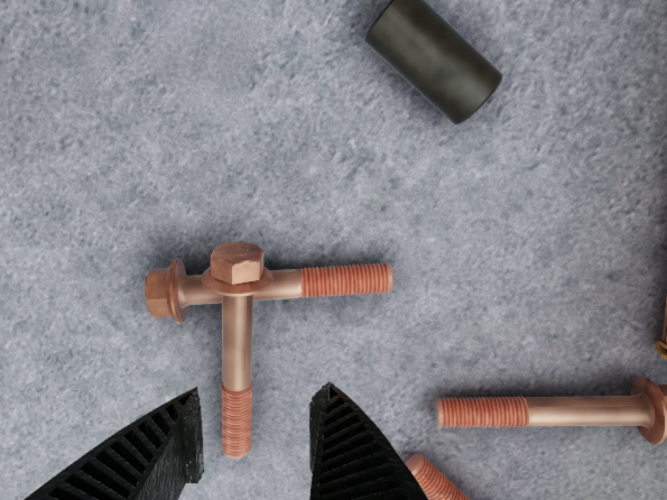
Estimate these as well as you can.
please estimate depth for the copper bolt located at x=233, y=264
Use millimetres. roughly 133 millimetres
What distance is the dark sleeve located at x=417, y=45 from the camera at in millimetres? roughly 133 millimetres
Where along the depth axis is the spot at x=35, y=233, counting from the camera in millimetres? roughly 159 millimetres
Is the spot at x=19, y=493 more in the foreground than the spot at x=492, y=70? no
Range to the spot at x=475, y=309 in millimetres? roughly 166 millimetres
distance camera the spot at x=361, y=230
Use millimetres. roughly 160 millimetres
How far is the dark sleeve located at x=417, y=45 located from the copper bolt located at x=233, y=264 in millimetres? roughly 75 millimetres
From this vantage point, how far off is the spot at x=55, y=51 in millimetres? roughly 149 millimetres
